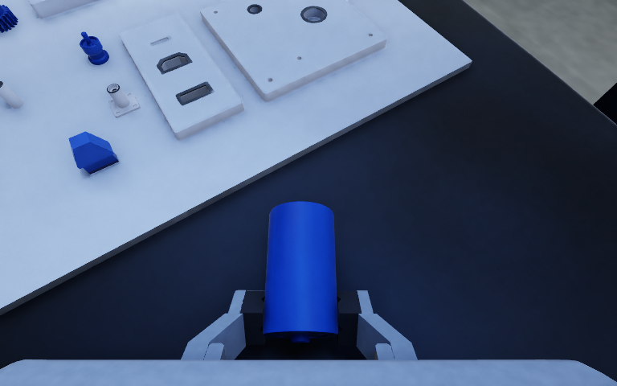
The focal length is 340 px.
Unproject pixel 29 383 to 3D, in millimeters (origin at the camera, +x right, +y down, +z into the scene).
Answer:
(-83, 56, 100)

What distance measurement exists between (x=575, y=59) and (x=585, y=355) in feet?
5.306

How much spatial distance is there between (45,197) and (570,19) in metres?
1.962

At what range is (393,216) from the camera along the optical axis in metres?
0.207

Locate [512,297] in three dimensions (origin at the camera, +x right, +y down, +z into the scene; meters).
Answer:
(0.112, 0.058, 0.185)

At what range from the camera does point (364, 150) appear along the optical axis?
230 millimetres

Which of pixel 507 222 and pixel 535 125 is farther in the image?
pixel 535 125

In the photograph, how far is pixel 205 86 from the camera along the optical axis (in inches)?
9.38

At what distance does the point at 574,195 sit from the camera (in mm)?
215

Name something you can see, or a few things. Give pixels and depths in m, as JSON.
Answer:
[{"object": "blue stepped cylinder", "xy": [96, 51], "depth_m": 0.250}, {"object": "large blue cylinder", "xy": [292, 290], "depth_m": 0.140}, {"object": "blue block", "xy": [101, 153], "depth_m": 0.203}]

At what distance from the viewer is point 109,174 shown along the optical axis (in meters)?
0.212

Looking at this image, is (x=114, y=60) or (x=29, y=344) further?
(x=114, y=60)

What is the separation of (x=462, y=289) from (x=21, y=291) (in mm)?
238

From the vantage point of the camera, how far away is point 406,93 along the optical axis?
246 millimetres

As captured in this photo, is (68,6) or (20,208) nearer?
(20,208)

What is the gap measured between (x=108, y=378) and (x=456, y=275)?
0.170 metres

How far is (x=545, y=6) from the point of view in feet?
4.933

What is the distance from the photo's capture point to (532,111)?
24.8 centimetres
